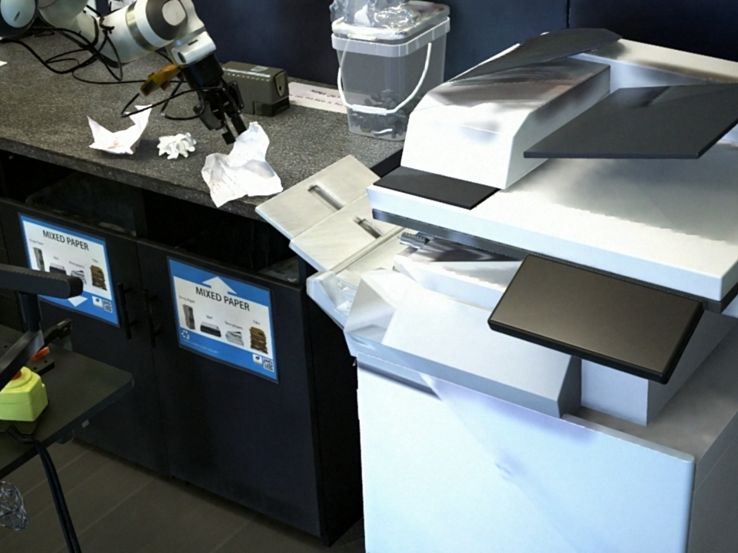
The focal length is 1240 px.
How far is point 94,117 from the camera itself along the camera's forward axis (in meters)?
2.920

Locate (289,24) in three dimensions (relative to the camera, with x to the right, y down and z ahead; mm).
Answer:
(-194, -614, 3040)

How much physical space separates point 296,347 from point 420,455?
22.78 inches

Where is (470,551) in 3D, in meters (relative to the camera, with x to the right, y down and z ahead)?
(0.173, 0.468, 2.108)

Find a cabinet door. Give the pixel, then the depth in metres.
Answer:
[221,345], 2.720 metres

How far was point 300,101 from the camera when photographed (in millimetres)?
2945

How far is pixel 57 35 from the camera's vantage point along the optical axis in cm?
350.8

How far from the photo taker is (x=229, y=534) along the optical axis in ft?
9.520

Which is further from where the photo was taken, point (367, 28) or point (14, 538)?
point (14, 538)

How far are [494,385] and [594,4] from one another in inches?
39.57

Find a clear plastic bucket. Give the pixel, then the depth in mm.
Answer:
(382, 92), 2657 mm

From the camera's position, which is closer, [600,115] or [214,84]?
[600,115]

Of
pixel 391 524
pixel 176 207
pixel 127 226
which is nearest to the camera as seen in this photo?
pixel 391 524

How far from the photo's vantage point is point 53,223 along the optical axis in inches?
113.76

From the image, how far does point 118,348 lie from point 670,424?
1515 mm

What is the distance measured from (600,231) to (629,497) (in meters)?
0.400

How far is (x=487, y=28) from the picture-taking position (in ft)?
8.916

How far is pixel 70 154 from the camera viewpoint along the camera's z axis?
2.727 meters

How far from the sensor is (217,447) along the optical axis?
2.888 m
